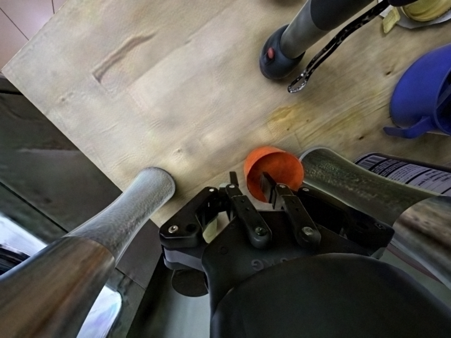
Q1. Sideways and up-down adjustment to point the claw at the spot at column 423, row 41? I need it in metres. Format: JSON Positive means left and down.
A1. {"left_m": -0.218, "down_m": -0.159}

Q2. Calculate the gripper-frame translation, excluding approach, that aligns the gripper with the spot at column 229, row 41. I need it in metres. Format: JSON Count left and down as positive.
A2. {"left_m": 0.022, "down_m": -0.156}

Q3. Would the spot at column 229, row 41 remain out ahead of the end effector after it moves 0.02 metres forward? Format: JSON
A3. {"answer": true}

